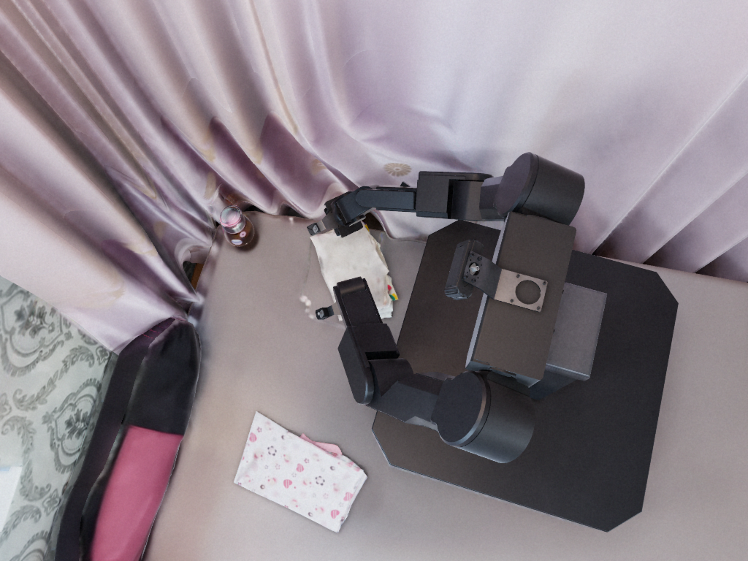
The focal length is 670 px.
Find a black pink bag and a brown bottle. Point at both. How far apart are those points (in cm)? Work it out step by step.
Black pink bag: at (93, 526), depth ≈ 153.0 cm
Brown bottle: at (246, 231), depth ≈ 181.8 cm
Offset in the image plane ≈ 75.8 cm
Depth offset = 181.8 - 153.0 = 28.8 cm
Straight-line distance = √(offset in the image plane² + depth offset²) = √(75.8² + 28.8²) = 81.1 cm
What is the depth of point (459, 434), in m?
1.01
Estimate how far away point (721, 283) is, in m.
1.82
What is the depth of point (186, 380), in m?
1.67
